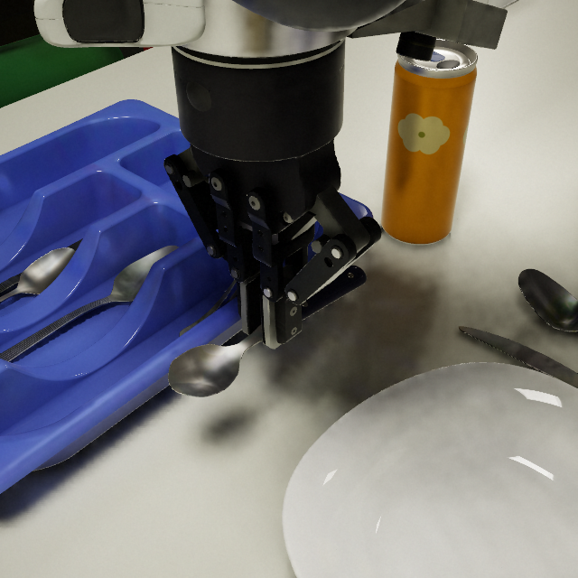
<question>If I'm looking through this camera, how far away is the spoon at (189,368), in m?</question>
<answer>Roughly 0.430 m</answer>
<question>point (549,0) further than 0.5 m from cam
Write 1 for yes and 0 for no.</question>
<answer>1</answer>
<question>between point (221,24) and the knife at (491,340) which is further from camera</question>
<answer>The knife at (491,340)</answer>
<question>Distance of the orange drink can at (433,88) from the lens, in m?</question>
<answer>Roughly 0.552 m</answer>
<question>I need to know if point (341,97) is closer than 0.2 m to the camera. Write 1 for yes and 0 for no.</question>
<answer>0</answer>
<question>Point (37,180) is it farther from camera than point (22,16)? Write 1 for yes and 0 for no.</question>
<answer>0</answer>
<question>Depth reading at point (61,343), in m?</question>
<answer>Roughly 0.549 m</answer>
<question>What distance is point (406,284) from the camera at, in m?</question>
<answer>Roughly 0.602 m</answer>
